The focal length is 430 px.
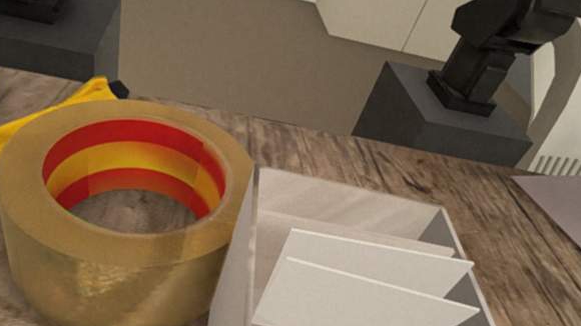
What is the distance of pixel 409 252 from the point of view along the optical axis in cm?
12.2

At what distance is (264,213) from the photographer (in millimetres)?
138

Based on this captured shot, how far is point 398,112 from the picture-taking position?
1.653 ft

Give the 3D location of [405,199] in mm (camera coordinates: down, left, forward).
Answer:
(14, -44, 165)

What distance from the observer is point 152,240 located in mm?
161

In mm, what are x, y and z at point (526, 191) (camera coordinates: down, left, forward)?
(26, -208, 382)

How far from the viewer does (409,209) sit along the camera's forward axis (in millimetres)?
167

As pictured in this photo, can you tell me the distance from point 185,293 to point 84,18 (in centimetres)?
33.0

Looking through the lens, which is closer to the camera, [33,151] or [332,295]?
[332,295]

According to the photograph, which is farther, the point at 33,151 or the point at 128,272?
the point at 33,151

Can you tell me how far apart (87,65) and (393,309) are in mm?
335

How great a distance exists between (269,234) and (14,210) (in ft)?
0.31

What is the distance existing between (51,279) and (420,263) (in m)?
0.13

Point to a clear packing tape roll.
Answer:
[131, 286]

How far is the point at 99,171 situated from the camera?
0.23 metres

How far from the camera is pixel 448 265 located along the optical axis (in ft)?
0.41

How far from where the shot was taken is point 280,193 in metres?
0.16

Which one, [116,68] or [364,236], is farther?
[116,68]
